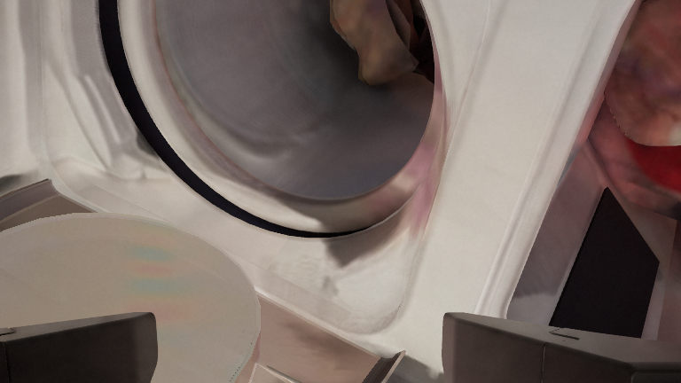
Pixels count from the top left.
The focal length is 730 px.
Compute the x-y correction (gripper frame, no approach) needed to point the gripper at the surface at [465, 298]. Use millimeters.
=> 67 millimeters right, 72 millimeters down
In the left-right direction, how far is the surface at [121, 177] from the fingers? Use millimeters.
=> 124 millimeters left
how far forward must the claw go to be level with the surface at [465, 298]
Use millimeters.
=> 188 millimeters
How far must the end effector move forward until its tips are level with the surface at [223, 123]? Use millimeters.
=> 360 millimeters
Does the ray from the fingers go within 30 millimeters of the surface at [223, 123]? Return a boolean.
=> False
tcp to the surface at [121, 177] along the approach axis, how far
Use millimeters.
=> 295 millimeters
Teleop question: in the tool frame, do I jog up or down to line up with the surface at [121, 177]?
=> Down
